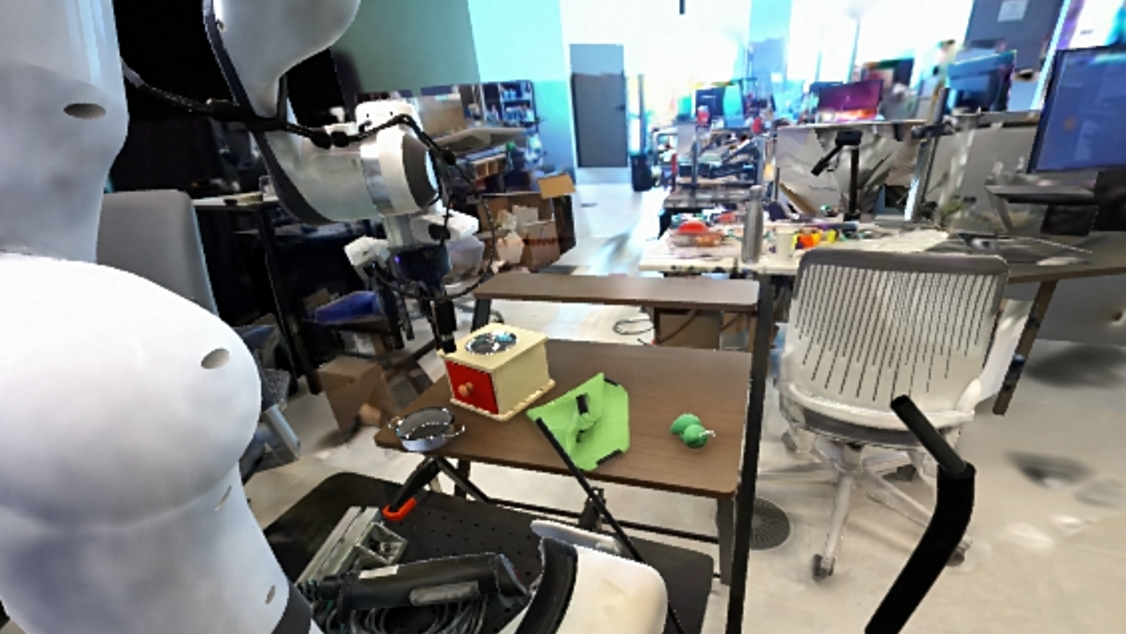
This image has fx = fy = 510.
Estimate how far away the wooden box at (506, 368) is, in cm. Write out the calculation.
Real size ≈ 18.7 cm
Edges: (450, 386), (545, 357)
Size in pixels = √((545 - 450)² + (386 - 357)²) = 99 px
Distance = focal length · real size / size in pixels = 510 · 18.7 / 99 = 96.3 cm
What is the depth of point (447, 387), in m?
1.034
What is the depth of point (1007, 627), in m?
1.246
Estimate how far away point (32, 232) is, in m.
0.246
